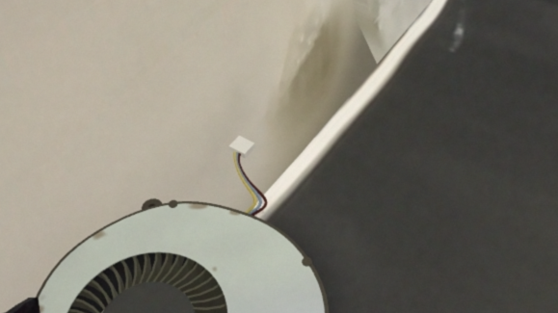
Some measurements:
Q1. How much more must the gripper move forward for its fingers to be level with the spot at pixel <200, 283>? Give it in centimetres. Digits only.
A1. 5.3

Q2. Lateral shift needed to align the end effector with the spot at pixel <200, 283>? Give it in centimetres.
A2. left: 2.9

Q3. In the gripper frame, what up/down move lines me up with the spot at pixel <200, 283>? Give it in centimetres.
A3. down: 1.4

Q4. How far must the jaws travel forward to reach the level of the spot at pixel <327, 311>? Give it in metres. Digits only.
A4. 0.041

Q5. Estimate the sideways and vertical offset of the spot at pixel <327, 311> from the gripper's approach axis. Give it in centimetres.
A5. right: 0.7 and down: 1.8

